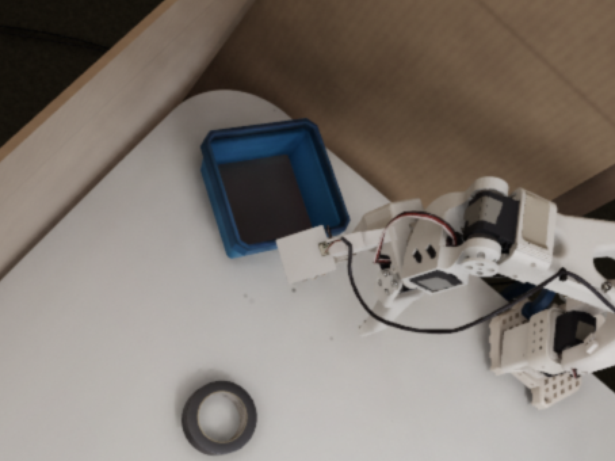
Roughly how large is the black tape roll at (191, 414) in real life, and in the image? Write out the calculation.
Actual size ~ 6.2 cm
Edges: (181, 418), (257, 418)
Apparent size = 257 - 181 = 76 px
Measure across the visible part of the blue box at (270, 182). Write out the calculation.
Actual size ~ 11.5 cm
Edges: (208, 197), (333, 169)
Apparent size = sqrt((333 - 208)**2 + (197 - 169)**2) = 128 px
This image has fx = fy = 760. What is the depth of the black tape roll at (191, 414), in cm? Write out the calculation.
Depth = focal length * actual size / apparent size = 760 * 6.2 / 76 = 62.0 cm
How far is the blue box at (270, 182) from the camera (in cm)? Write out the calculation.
Depth = focal length * actual size / apparent size = 760 * 11.5 / 128 = 68.3 cm
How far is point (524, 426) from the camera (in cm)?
75.7
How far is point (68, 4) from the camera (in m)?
1.52
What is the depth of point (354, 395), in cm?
69.3
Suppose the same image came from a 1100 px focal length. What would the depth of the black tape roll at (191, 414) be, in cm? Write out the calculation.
Depth = focal length * actual size / apparent size = 1100 * 6.2 / 76 = 89.7 cm
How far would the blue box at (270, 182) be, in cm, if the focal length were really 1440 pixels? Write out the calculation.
Depth = focal length * actual size / apparent size = 1440 * 11.5 / 128 = 129.4 cm
